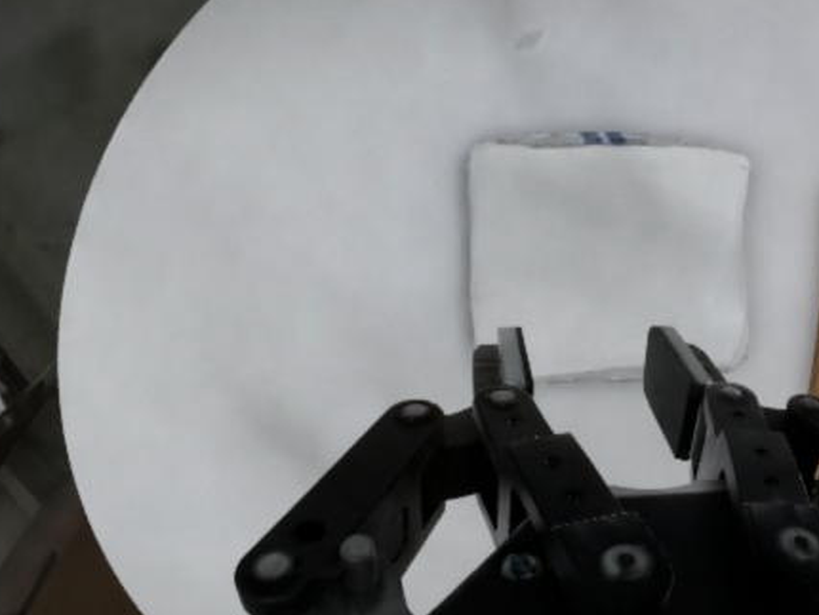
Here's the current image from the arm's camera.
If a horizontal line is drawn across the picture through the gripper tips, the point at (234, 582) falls below it.
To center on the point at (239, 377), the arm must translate left.
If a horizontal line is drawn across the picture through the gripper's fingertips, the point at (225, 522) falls below it.
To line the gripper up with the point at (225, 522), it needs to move 20.2 cm left.
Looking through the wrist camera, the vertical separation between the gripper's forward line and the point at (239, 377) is 9.0 cm down.
